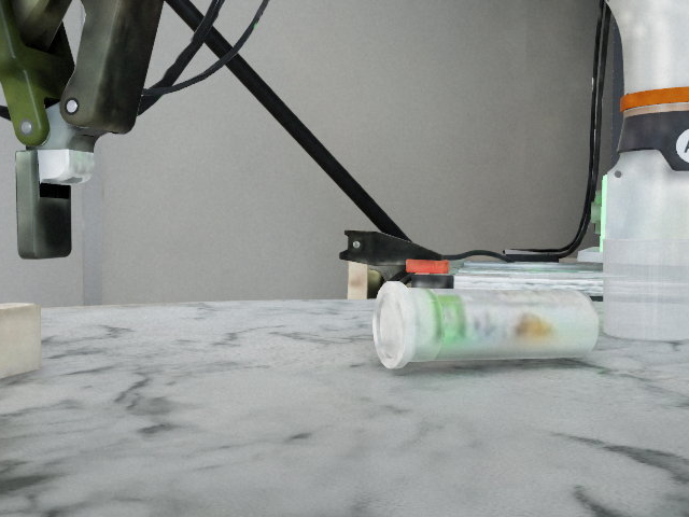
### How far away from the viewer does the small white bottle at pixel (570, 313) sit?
Approximately 32.0 centimeters

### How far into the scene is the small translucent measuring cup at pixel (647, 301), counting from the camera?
Approximately 38.4 centimeters

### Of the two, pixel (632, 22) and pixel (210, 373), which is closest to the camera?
Pixel (210, 373)

